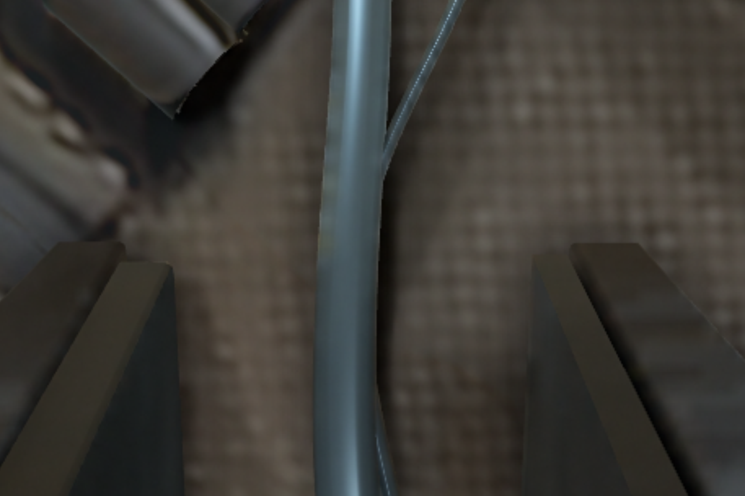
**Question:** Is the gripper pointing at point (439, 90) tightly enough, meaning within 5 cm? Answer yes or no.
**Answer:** yes

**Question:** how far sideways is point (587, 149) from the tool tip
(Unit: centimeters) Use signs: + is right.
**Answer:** 1.5

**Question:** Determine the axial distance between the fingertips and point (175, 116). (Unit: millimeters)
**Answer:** 6

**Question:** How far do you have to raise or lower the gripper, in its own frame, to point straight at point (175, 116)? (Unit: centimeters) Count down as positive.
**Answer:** -1.8

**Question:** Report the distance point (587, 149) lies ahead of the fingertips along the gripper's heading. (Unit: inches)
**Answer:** 0.2

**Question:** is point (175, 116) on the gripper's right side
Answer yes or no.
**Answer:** no

